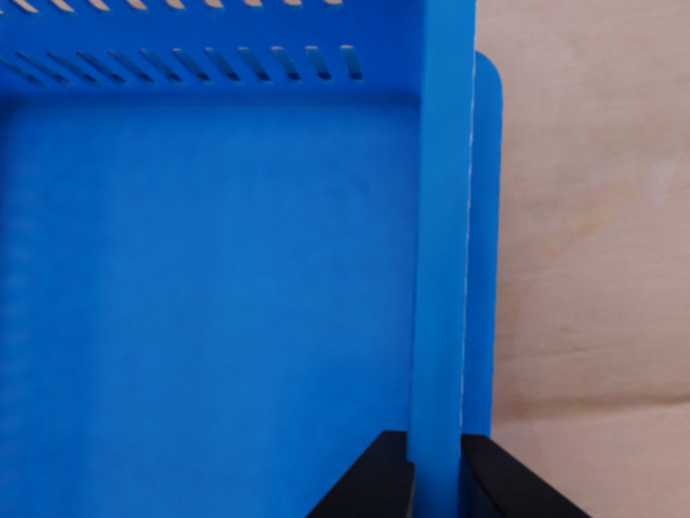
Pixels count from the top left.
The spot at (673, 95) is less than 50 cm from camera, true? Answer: yes
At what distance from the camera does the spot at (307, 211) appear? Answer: ~16.3 cm
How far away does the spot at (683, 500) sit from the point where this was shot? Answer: ~21.8 cm
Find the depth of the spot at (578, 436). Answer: ~22.5 cm
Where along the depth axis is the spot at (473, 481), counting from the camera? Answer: ~9.3 cm
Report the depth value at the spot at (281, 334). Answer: ~16.2 cm
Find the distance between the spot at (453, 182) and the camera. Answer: ~9.7 cm
